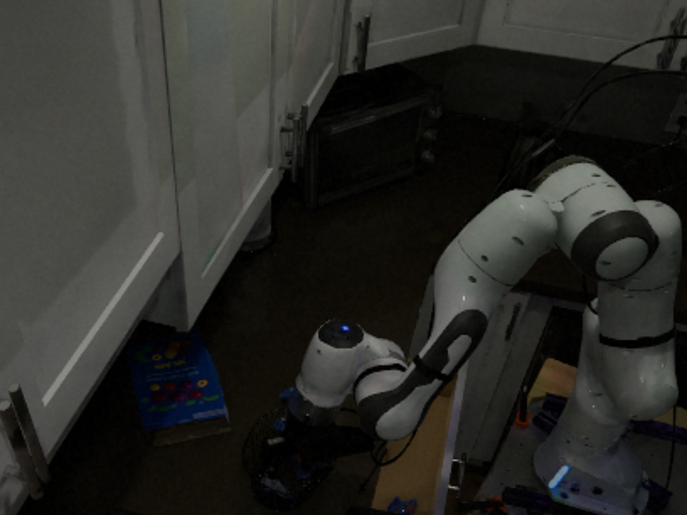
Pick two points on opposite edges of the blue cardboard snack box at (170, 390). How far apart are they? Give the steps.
Physical span ~ 17.7 cm
Opposite edges: (136, 399), (218, 379)
Span in the image = sqrt((218 - 136)**2 + (399 - 379)**2) = 84 px
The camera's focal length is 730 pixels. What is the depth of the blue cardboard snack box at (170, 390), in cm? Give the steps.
Depth = focal length * physical span / span in the image = 730 * 17.7 / 84 = 153.8 cm
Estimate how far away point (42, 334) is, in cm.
69.8
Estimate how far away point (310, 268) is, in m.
1.913
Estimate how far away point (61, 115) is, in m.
0.643
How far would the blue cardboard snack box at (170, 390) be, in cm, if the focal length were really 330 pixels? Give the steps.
Depth = focal length * physical span / span in the image = 330 * 17.7 / 84 = 69.5 cm
